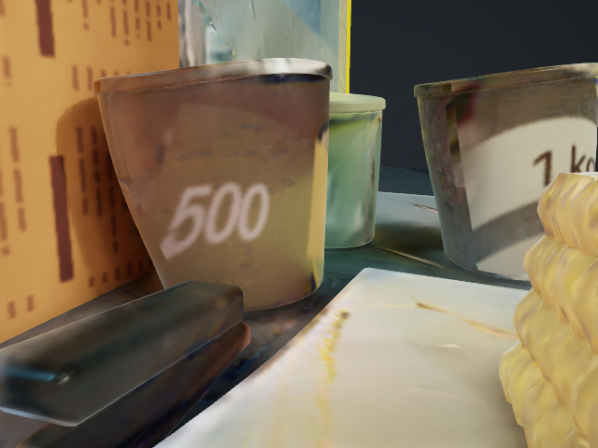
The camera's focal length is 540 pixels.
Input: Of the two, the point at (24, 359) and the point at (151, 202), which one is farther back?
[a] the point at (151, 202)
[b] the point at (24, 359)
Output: [a] the point at (151, 202)
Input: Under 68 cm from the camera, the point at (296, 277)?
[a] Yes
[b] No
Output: [a] Yes
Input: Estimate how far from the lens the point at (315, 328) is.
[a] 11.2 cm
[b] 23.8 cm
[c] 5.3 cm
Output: [b] 23.8 cm
